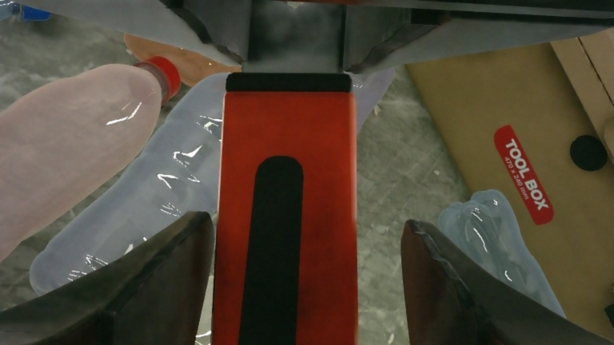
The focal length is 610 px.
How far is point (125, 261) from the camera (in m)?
0.110
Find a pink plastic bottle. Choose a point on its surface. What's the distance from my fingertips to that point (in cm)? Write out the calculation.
Where the fingertips would meet: pixel (309, 208), depth ≈ 14.5 cm
Pink plastic bottle: pixel (44, 135), depth ≈ 29.3 cm
Ahead = object depth − fingertip depth = 29.3 − 14.5 = 14.8 cm
Right of the fingertips ≈ -12.6 cm
Down from the fingertips ≈ -2.6 cm
Distance = √(ahead² + right² + down²) = √(14.8² + (-12.6)² + (-2.6)²) = 19.6 cm
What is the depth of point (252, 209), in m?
0.133
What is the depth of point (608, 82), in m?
0.388
